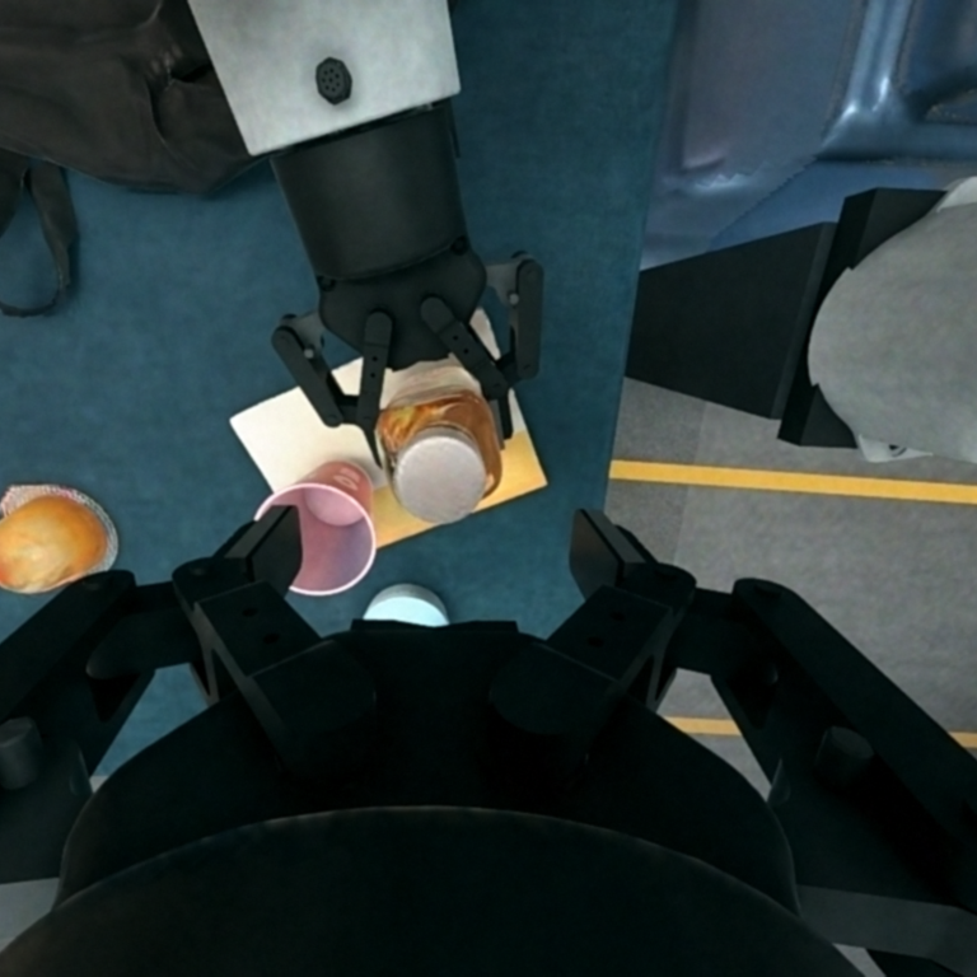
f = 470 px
Measured in the wrist cam image, the orange jelly cup at column 70, row 531's vertical distance from the end effector's aim line is 0.094 m down.
Along where the gripper points, the separation between its tips and the orange jelly cup at column 70, row 531 is 0.203 m.
To aim the arm at the spot at column 391, row 528, jog it 0.041 m left and 0.102 m down.
To line the gripper up with the spot at column 36, row 569, it should move 0.308 m left and 0.115 m down.
The off-center distance of the orange jelly cup at column 70, row 531 from the gripper centerline is 0.295 m left.
The distance between the lens and the spot at column 391, row 528 is 0.400 m.
